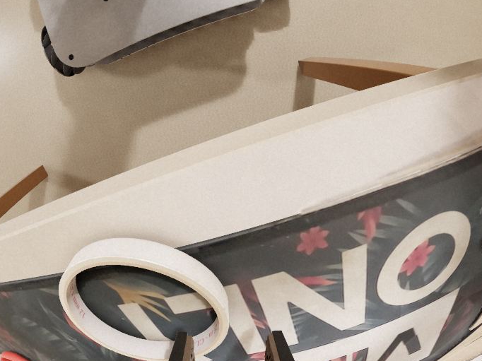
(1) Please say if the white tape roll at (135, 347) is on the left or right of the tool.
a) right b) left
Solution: b
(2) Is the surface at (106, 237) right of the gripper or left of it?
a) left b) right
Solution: a
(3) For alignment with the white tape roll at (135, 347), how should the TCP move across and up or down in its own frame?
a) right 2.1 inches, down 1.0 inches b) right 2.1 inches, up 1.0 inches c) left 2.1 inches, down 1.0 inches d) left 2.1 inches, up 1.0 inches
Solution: c
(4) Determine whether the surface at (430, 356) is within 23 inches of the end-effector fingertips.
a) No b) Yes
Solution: b
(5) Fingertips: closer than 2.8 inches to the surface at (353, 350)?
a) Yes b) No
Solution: b
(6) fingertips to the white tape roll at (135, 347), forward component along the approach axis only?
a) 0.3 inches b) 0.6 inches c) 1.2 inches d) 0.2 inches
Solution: c
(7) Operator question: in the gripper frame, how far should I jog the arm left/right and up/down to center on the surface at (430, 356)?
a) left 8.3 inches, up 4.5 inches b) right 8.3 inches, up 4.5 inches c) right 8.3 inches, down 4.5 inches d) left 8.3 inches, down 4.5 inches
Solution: c
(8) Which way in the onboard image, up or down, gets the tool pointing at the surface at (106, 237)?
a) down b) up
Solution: b
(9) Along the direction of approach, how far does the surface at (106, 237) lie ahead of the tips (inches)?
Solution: 0.6 inches
